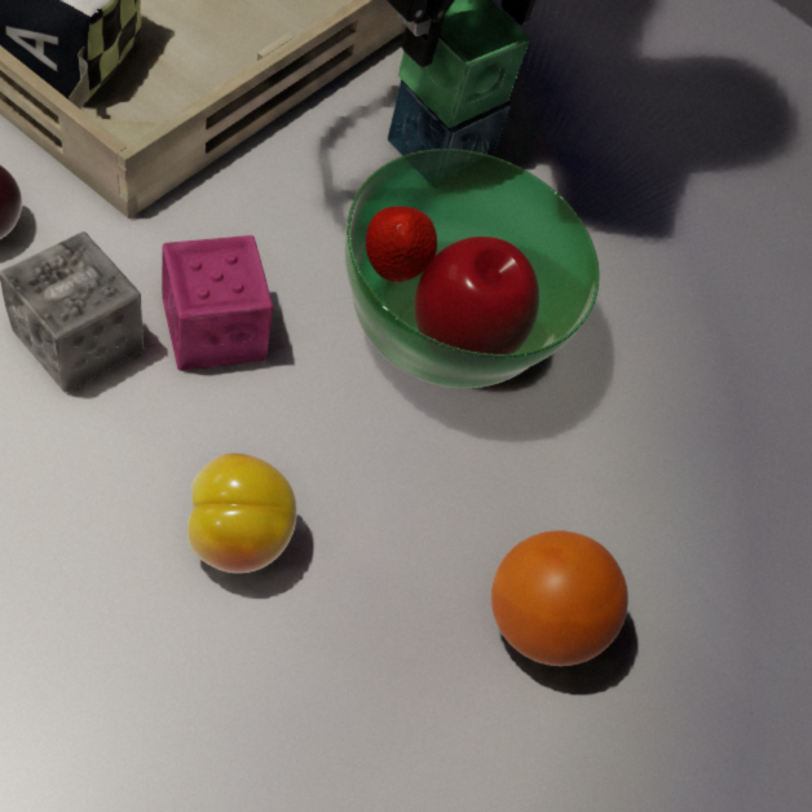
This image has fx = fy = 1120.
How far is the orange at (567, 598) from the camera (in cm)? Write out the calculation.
Actual span: about 7.2 cm
Edge pixels: (491, 598), (628, 598)
Span in pixels = 628 - 491 = 137 px
Distance = focal length * actual span / span in pixels = 1120 * 7.2 / 137 = 58.9 cm
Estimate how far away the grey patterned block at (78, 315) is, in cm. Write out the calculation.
Actual span: about 7.5 cm
Edge pixels: (42, 250), (108, 369)
Span in pixels = sqrt((108 - 42)^2 + (369 - 250)^2) = 136 px
Distance = focal length * actual span / span in pixels = 1120 * 7.5 / 136 = 61.8 cm
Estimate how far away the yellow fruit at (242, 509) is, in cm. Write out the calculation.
Actual span: about 6.1 cm
Edge pixels: (236, 572), (248, 455)
Span in pixels = sqrt((248 - 236)^2 + (572 - 455)^2) = 118 px
Distance = focal length * actual span / span in pixels = 1120 * 6.1 / 118 = 57.9 cm
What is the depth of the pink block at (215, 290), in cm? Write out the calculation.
Actual span: about 7.4 cm
Edge pixels: (209, 239), (225, 364)
Span in pixels = sqrt((225 - 209)^2 + (364 - 239)^2) = 126 px
Distance = focal length * actual span / span in pixels = 1120 * 7.4 / 126 = 65.8 cm
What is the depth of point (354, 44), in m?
0.795
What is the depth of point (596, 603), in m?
0.571
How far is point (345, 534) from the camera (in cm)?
63.6
